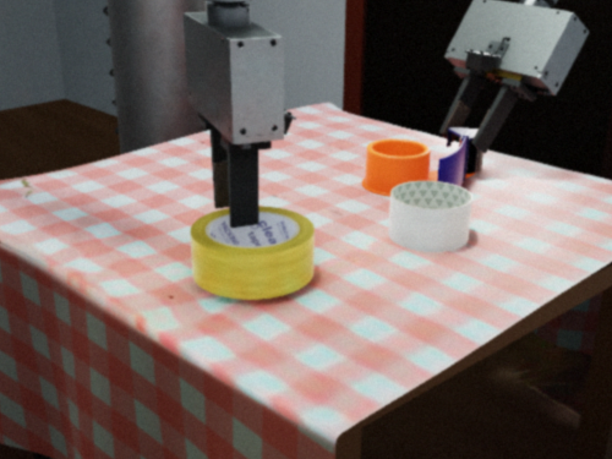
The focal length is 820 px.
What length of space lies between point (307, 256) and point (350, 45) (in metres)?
1.87

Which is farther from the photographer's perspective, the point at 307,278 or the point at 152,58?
the point at 152,58

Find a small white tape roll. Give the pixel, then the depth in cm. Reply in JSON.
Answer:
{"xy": [421, 229], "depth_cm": 77.5}

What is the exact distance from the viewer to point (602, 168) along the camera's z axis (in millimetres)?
1857

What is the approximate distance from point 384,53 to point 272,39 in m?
1.84

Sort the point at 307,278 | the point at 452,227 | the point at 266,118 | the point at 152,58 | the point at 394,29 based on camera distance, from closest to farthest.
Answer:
the point at 266,118
the point at 307,278
the point at 452,227
the point at 152,58
the point at 394,29

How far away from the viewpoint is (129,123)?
1.35 metres

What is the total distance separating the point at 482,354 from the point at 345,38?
193.8 cm

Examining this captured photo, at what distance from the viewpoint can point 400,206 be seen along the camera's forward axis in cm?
78.1

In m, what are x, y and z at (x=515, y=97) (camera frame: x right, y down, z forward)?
(0.246, -0.155, 0.951)

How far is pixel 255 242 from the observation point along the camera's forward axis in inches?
30.42

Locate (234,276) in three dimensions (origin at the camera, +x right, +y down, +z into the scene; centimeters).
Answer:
(-6.0, 3.9, 68.5)

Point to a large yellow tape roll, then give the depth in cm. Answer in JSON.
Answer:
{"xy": [229, 266], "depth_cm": 68.2}

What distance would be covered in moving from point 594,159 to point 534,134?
178 mm

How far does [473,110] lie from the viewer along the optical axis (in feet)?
7.40

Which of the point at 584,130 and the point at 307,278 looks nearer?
the point at 307,278

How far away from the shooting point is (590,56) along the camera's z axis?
1.97 m

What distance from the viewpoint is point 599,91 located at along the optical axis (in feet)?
6.50

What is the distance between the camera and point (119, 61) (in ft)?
4.33
